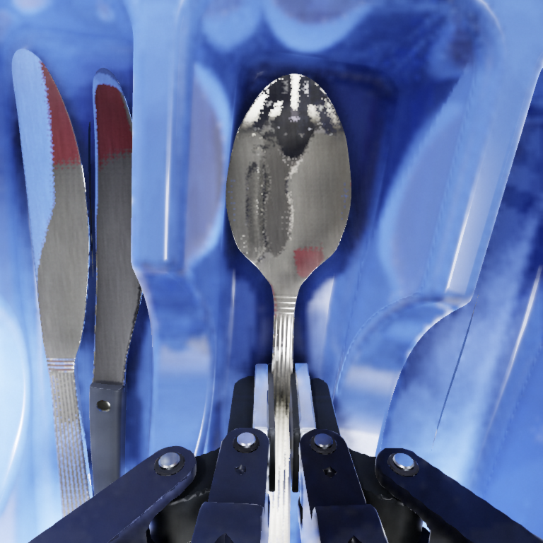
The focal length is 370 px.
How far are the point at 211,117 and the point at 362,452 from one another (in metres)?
0.13

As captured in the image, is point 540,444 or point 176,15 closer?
point 176,15

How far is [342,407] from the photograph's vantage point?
0.14 meters

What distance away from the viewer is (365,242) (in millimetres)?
121

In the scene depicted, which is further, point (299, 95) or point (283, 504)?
point (283, 504)

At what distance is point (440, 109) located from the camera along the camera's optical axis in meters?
0.09

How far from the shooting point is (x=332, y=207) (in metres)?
0.12

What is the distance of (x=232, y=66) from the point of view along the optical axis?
0.330ft

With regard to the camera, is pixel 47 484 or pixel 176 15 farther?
pixel 47 484

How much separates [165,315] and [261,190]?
4.9 centimetres

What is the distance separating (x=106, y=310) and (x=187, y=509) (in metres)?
0.07

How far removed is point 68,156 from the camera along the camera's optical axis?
11.7 centimetres

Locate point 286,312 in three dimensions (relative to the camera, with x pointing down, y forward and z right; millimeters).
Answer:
(13, 124, 5)

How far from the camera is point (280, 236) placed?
0.12 meters

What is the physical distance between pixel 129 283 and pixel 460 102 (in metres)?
0.11

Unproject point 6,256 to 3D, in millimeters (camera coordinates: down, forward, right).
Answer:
(-5, 120, -85)

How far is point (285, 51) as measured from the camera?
103mm
